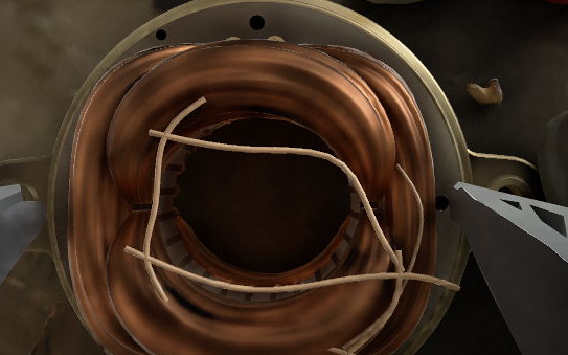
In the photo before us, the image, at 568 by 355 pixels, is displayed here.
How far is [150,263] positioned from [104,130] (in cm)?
2.6

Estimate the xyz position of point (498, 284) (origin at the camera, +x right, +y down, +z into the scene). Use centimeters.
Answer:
(3.3, 1.7, 9.2)

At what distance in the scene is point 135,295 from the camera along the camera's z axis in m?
0.104

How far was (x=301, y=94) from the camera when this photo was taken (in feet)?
0.344

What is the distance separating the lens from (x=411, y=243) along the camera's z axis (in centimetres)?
11.1

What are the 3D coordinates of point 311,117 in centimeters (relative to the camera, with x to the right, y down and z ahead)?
(0.5, -1.1, 10.8)

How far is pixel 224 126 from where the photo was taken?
0.582 ft

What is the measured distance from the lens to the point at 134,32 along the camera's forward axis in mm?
144

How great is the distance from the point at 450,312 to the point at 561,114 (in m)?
0.065

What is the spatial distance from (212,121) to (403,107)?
0.036m

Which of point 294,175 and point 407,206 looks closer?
point 407,206

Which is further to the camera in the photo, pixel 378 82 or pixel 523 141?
pixel 523 141

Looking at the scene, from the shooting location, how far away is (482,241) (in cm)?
9.7

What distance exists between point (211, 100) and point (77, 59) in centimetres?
8.9

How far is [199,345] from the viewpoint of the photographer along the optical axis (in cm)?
10.4

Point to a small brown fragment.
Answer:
(492, 94)

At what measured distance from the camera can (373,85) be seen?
11.1cm

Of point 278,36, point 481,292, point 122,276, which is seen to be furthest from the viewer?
point 481,292
